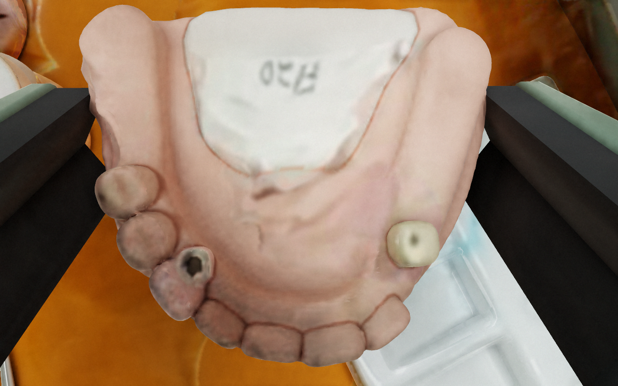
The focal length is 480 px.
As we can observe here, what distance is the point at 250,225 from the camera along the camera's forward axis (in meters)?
0.08

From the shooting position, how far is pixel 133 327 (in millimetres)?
212

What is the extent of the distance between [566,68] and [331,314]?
0.708 feet

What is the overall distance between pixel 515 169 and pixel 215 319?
0.179 feet

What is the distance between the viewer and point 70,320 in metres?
0.21

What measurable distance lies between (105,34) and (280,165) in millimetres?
33

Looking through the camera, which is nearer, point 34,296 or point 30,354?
point 34,296

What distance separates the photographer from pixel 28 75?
183 mm

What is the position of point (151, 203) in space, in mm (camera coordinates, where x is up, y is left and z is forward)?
(-2, 22, 69)

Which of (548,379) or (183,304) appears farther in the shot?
(548,379)

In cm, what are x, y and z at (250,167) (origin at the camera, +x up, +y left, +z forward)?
(0.4, 1.0, 8.0)

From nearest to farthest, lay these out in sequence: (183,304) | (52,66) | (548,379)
(183,304) → (548,379) → (52,66)

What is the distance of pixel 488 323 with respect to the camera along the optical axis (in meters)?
0.20

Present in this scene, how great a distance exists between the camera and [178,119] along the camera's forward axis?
82 mm

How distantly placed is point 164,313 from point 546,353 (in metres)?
0.16

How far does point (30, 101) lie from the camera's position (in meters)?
0.08

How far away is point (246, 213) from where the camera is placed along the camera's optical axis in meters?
0.08

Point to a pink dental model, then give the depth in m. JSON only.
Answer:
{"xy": [340, 195], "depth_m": 0.077}
